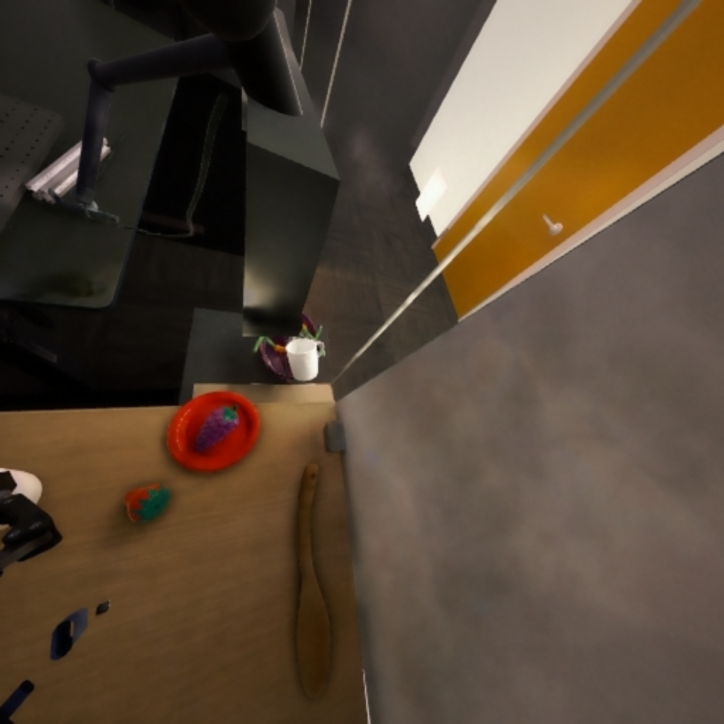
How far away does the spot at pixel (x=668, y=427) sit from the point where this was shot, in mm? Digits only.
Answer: 139
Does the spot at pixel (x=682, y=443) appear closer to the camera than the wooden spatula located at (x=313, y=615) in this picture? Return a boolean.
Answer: True
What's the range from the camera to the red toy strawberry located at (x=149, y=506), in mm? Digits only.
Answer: 306
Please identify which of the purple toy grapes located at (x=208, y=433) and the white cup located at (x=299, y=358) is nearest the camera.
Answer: purple toy grapes
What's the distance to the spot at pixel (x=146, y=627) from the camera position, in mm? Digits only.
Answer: 290
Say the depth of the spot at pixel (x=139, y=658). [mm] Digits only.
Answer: 278
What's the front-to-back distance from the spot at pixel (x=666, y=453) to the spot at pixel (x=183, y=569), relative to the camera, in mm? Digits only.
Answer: 184
